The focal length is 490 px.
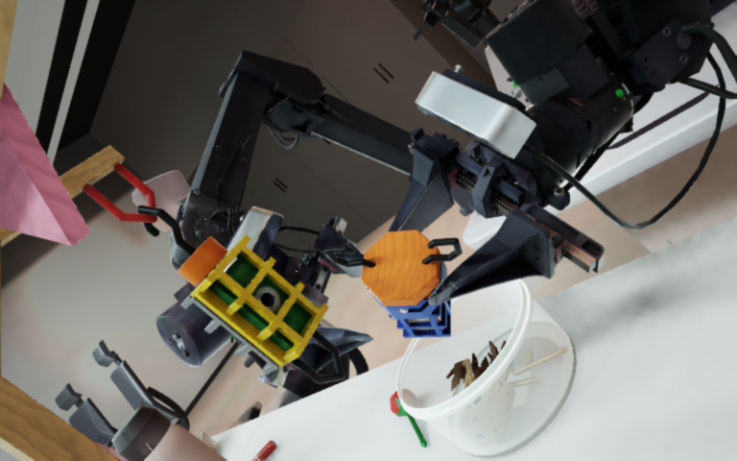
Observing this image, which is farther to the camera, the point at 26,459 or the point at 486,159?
the point at 486,159

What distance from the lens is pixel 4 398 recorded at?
0.187 m

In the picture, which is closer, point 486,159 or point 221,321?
point 221,321

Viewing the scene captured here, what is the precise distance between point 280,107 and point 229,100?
0.084 m

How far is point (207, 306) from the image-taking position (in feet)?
0.852

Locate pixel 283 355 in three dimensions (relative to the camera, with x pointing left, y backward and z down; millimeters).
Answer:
(47, -270, 69)

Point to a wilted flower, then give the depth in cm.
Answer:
[463, 366], 49.1 cm

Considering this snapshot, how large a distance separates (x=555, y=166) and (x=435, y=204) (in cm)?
11.0

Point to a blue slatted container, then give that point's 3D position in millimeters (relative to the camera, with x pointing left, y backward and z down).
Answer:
(427, 308), at (-40, -333, 53)

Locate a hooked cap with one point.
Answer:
(410,256)

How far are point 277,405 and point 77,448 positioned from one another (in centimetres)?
174.6

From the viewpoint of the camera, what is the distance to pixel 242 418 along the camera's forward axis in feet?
4.464

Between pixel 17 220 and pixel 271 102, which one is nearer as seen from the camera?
pixel 17 220

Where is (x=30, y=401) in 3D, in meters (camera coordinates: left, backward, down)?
(0.132, -0.191, 0.067)

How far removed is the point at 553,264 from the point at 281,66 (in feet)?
1.483

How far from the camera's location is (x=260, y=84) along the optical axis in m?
0.622

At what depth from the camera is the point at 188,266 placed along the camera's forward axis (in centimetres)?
26.1

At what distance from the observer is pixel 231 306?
0.841ft

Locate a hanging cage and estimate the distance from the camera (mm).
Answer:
(212, 304), 258 mm

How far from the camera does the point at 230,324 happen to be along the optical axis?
26.2cm

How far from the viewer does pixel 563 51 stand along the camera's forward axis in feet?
1.078
